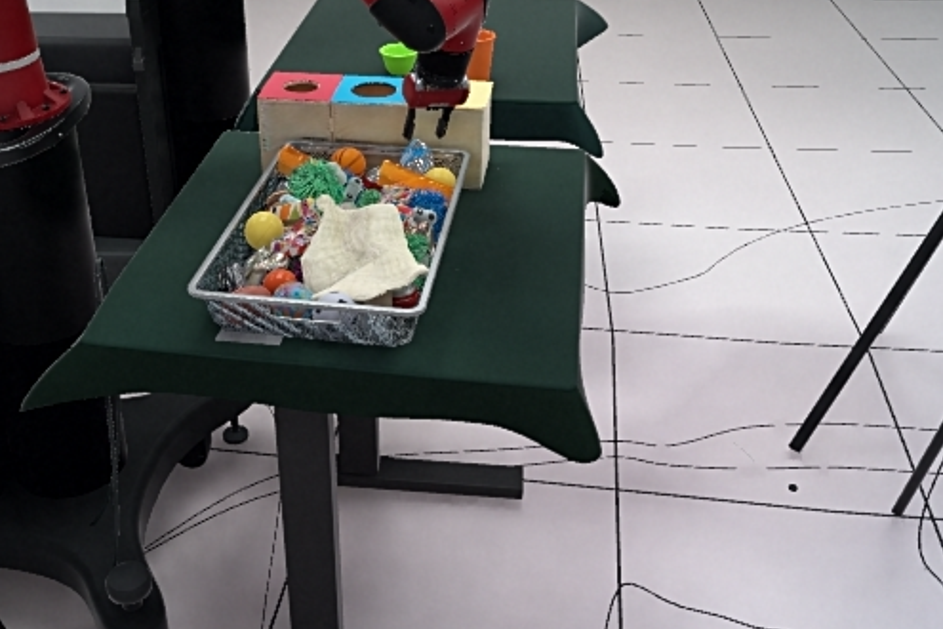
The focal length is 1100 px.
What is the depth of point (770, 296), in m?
2.934
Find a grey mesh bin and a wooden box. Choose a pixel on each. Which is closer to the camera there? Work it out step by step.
Grey mesh bin: at (267, 336), depth ≈ 150.9 cm
Wooden box: at (288, 100), depth ≈ 189.0 cm
Depths: 150.9 < 189.0
Closer: grey mesh bin
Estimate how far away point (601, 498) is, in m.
2.268
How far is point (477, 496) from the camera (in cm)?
228.7
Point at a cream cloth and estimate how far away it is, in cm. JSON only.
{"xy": [347, 254], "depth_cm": 157.6}
